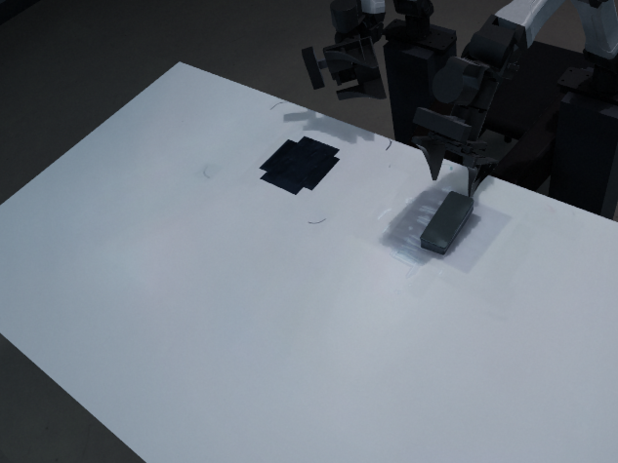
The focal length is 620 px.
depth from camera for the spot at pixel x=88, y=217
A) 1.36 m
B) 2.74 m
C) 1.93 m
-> A) 1.36 m
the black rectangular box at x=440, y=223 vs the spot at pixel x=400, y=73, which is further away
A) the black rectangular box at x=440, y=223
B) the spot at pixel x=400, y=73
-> B) the spot at pixel x=400, y=73
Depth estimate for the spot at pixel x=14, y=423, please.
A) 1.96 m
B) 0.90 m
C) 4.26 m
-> A) 1.96 m
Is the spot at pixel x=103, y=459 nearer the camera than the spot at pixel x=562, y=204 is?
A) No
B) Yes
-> A) No
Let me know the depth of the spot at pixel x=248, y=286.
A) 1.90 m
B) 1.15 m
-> B) 1.15 m
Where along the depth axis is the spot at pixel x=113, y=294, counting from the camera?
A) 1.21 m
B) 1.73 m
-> A) 1.21 m
